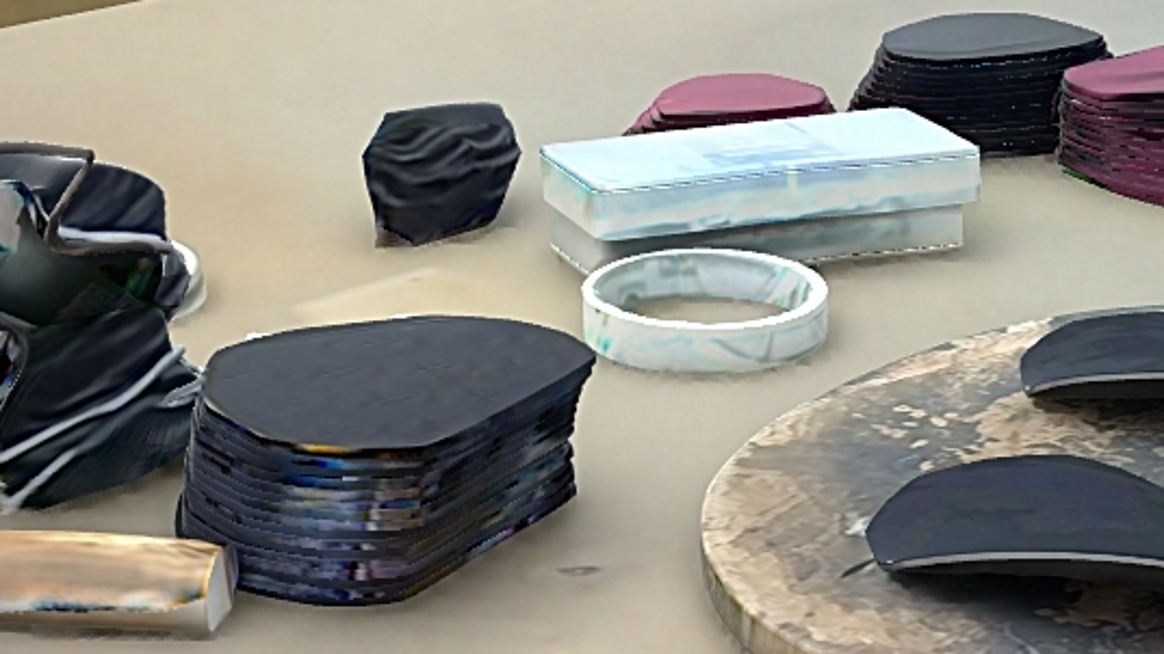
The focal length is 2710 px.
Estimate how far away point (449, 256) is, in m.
1.098
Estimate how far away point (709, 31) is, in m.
1.465
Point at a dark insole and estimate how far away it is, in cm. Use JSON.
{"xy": [1156, 538], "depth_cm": 77.2}
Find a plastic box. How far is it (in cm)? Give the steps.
Pixel: (887, 211)
Opposite edges: (550, 217), (979, 173)
Size in pixels = √((979 − 550)² + (217 − 173)²) = 431 px
True size ≈ 17.1 cm
Distance from the camera = focal length × true size ÷ size in pixels = 2710 × 17.1 ÷ 431 = 107.5 cm
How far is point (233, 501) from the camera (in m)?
0.783
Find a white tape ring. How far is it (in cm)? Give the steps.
Pixel: (694, 338)
Opposite edges: (583, 311), (825, 311)
Size in pixels = 825 − 583 = 242 px
True size ≈ 8.7 cm
Distance from the camera = focal length × true size ÷ size in pixels = 2710 × 8.7 ÷ 242 = 97.4 cm
